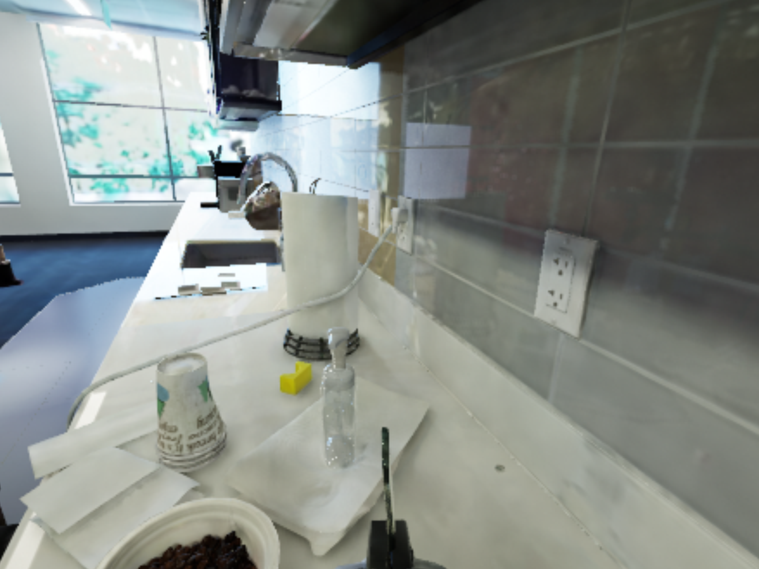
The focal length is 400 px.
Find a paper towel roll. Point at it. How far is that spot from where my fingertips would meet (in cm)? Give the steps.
Where the fingertips would meet: pixel (389, 545), depth ≈ 16.2 cm
Paper towel roll: pixel (310, 256), depth ≈ 76.8 cm
Ahead = object depth - fingertip depth = 76.8 - 16.2 = 60.6 cm
Right of the fingertips ≈ -14.2 cm
Down from the fingertips ≈ -16.9 cm
Distance = √(ahead² + right² + down²) = √(60.6² + (-14.2)² + (-16.9)²) = 64.5 cm
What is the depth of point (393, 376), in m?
0.777
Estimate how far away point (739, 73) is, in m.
0.304
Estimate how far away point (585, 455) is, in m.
0.460
